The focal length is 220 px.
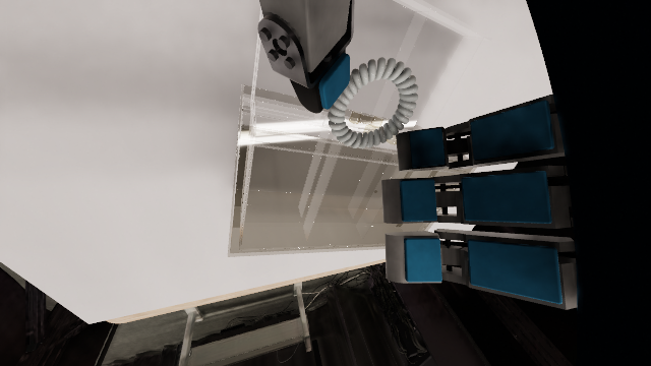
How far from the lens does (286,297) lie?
1.791 metres

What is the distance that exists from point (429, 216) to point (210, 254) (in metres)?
0.345

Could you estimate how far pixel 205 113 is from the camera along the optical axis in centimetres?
22.3

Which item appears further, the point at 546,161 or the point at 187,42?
the point at 546,161

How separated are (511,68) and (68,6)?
0.454m

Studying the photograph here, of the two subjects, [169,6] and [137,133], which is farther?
[137,133]

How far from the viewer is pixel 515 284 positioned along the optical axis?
96 mm

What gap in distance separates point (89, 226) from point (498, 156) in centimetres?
40.6

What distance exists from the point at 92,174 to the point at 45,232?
10.5cm

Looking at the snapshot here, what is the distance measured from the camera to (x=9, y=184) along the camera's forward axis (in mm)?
213

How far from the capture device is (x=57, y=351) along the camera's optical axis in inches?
35.04

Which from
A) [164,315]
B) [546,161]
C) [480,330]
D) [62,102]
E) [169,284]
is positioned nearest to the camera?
[62,102]

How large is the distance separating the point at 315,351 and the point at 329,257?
4.045 ft

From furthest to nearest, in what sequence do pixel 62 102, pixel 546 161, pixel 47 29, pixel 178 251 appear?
pixel 546 161 → pixel 178 251 → pixel 62 102 → pixel 47 29

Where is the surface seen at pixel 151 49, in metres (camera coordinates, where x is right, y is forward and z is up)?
(-0.146, 0.182, 0.112)

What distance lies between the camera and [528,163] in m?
1.199

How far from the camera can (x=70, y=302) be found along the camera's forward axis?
326 mm

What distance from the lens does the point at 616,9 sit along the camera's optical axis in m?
0.024

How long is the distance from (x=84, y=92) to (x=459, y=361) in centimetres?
168.7

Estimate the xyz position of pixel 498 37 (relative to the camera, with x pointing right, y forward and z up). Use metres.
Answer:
(0.207, 0.260, 0.174)

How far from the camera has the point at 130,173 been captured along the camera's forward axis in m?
0.238

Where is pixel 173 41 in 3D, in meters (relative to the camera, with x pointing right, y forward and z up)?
(-0.128, 0.183, 0.119)
